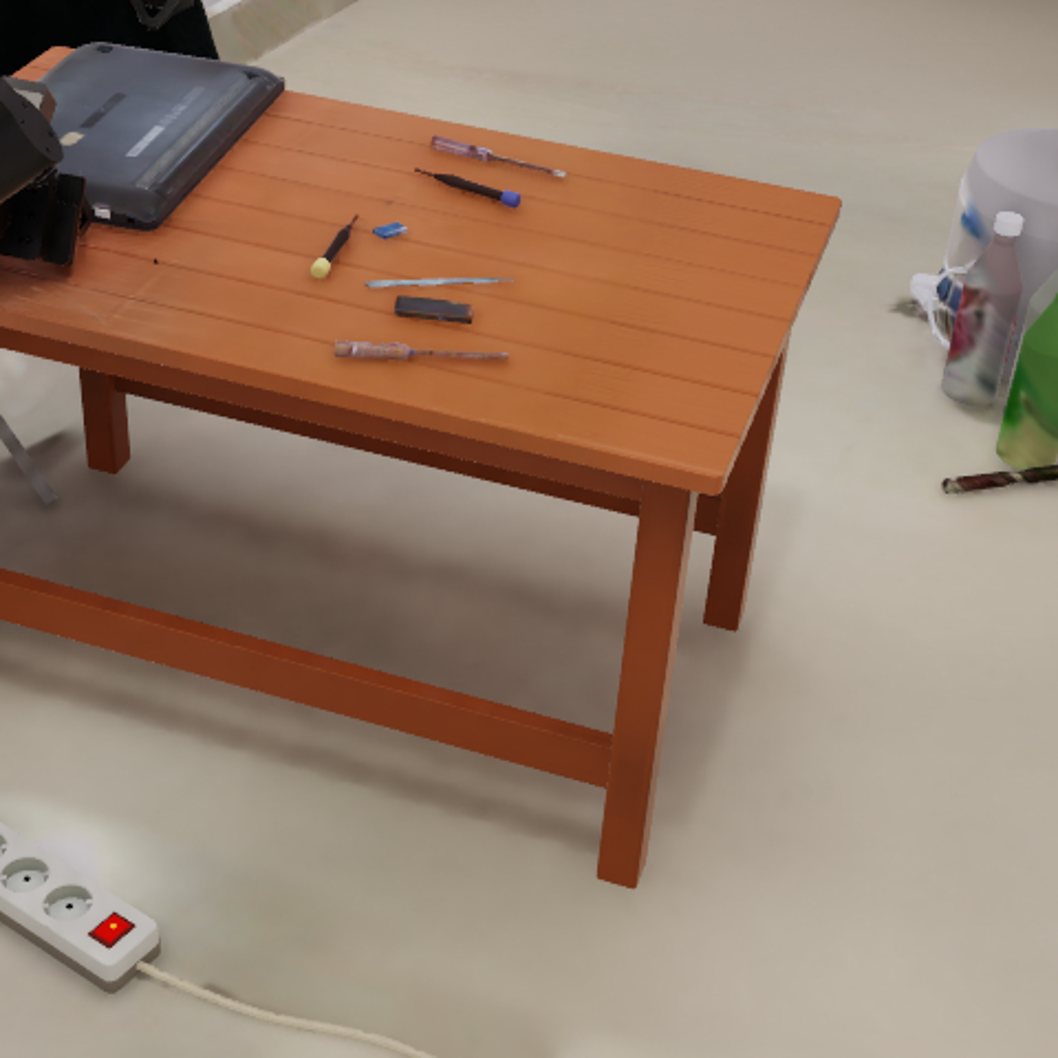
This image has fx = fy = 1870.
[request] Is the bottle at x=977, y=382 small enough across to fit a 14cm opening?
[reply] yes
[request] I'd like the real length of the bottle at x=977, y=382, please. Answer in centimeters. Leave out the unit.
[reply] 23
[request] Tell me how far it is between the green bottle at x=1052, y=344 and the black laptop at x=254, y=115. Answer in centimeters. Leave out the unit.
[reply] 89
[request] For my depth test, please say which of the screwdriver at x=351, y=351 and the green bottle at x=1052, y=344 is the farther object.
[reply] green bottle
